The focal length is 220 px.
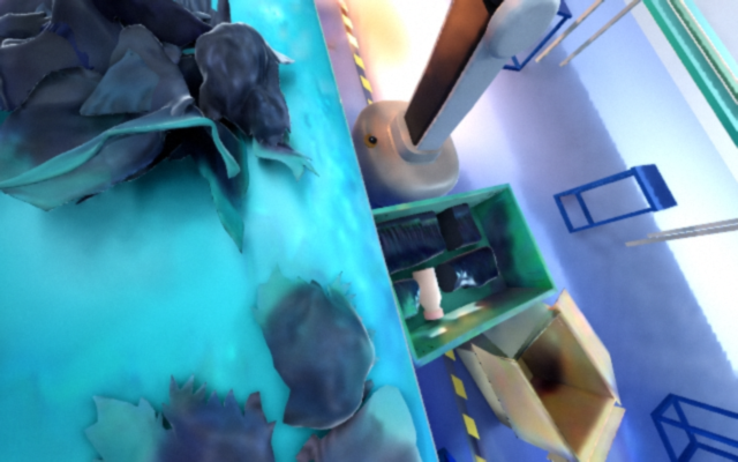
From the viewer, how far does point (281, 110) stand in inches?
11.53

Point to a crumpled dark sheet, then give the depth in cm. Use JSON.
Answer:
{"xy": [285, 154], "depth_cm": 29.3}

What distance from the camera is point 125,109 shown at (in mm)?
229

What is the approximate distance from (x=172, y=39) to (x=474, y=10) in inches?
25.45

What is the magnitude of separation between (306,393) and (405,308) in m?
0.450

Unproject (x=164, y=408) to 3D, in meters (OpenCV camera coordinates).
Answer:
(-0.184, 0.159, 0.198)

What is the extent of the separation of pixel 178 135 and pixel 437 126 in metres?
0.805

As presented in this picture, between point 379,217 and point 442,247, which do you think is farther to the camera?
point 442,247

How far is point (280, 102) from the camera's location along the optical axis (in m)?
0.293

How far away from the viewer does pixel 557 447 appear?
2.592 feet

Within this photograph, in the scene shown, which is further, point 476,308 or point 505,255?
point 505,255

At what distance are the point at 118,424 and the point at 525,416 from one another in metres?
1.071

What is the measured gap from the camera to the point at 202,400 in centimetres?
21.2

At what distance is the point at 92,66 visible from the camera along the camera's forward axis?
0.731 ft

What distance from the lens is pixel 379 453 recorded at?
0.228 metres

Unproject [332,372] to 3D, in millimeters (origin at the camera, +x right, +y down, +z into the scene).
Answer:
(-38, 147, 229)

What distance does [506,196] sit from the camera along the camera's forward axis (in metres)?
0.842

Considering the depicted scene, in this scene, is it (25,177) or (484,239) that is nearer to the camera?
(25,177)
